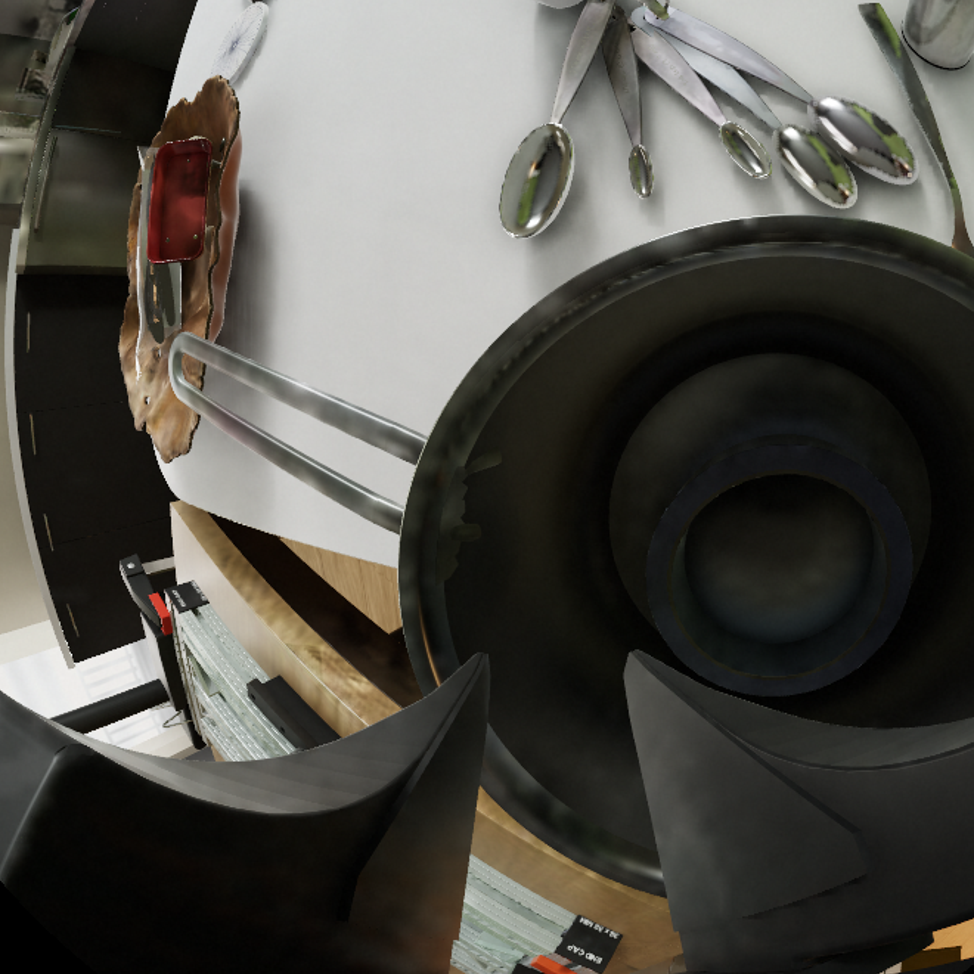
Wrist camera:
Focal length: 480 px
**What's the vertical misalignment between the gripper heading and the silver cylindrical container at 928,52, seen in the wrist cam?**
up by 18.7 centimeters

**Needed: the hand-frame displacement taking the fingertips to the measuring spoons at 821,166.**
right by 9.5 centimeters, up by 12.4 centimeters, forward by 8.8 centimeters

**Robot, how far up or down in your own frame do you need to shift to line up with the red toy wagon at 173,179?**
up by 14.7 centimeters

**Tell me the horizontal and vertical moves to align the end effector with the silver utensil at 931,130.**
right by 14.1 centimeters, up by 15.0 centimeters

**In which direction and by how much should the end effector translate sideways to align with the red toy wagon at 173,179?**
left by 28.5 centimeters

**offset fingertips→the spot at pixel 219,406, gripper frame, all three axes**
left by 11.5 centimeters, up by 4.4 centimeters, forward by 5.9 centimeters

